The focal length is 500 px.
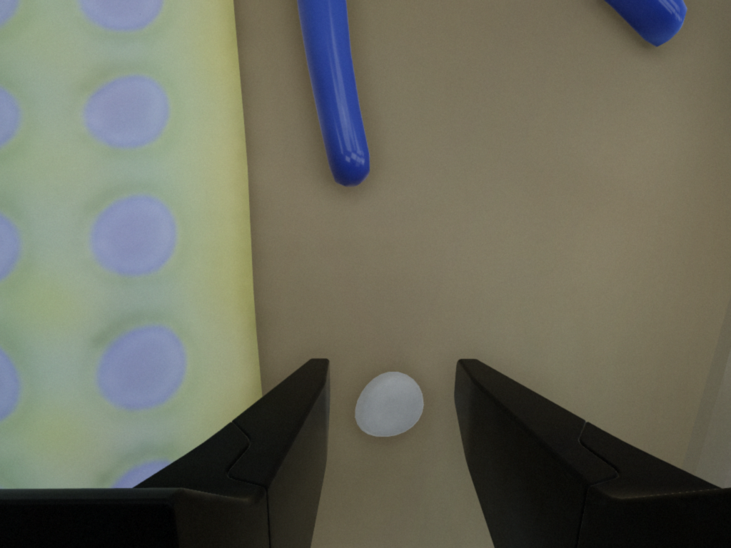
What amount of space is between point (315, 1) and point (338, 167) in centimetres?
3.9

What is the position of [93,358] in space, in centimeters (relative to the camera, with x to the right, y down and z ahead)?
(-6.0, 1.9, 11.1)

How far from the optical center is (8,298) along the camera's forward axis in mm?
110

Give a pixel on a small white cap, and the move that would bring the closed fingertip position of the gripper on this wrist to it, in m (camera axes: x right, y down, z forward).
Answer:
(392,413), offset (0.000, 0.008, 0.003)

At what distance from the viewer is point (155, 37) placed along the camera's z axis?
0.399 feet

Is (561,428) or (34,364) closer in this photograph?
(561,428)

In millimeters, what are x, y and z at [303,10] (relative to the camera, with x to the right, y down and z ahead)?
(-15, -63, 120)

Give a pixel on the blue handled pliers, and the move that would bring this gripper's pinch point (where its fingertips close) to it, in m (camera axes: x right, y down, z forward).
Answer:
(315, 17), offset (-0.017, -0.083, 0.006)

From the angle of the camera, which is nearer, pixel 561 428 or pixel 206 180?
pixel 561 428

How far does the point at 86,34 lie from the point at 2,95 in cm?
2.3

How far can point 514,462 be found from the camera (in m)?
0.077

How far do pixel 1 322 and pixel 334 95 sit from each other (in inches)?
3.48

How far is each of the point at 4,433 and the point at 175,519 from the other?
0.318 ft

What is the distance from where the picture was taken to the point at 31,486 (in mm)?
106

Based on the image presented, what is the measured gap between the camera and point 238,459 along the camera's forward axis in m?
0.064

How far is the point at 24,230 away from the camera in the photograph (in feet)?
0.368

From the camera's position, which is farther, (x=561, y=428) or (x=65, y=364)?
(x=65, y=364)

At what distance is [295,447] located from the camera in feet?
0.232

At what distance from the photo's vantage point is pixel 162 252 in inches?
4.54
